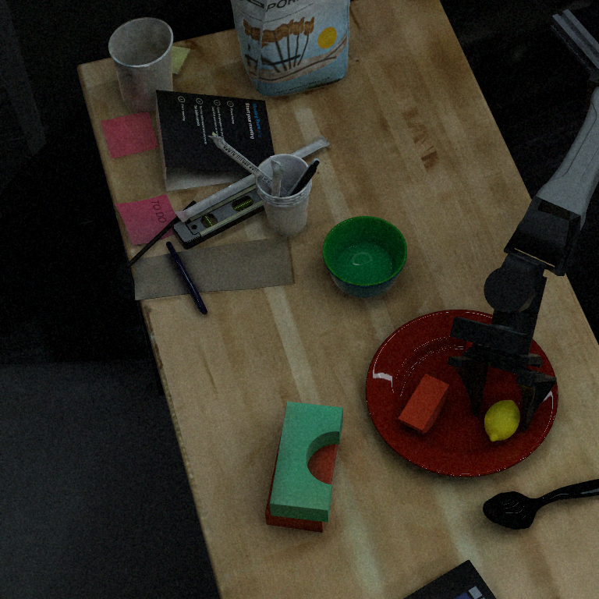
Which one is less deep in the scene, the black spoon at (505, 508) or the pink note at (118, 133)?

Going with the black spoon.

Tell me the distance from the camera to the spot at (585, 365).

Looks like 2.10 m.

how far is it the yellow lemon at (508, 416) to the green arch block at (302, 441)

Looks like 0.27 m.

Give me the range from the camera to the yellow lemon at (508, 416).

2.00 m from the camera.

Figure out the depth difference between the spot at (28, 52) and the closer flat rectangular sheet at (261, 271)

It's 0.48 m deeper.

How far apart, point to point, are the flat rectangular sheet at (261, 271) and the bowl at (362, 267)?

The distance is about 0.15 m.

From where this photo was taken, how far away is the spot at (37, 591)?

It's roughly 2.99 m from the lens.

